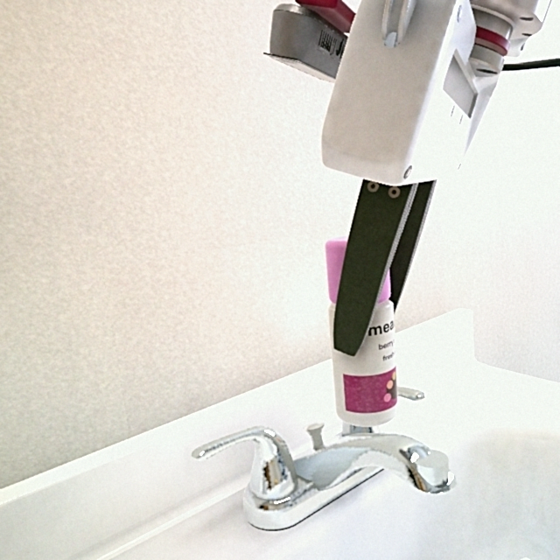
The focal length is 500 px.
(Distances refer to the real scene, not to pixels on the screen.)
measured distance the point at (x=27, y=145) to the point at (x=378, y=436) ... 313 mm.
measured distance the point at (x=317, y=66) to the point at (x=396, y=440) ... 244 mm.
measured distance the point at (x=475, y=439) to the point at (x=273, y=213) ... 294 mm.
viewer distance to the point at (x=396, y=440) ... 342 mm.
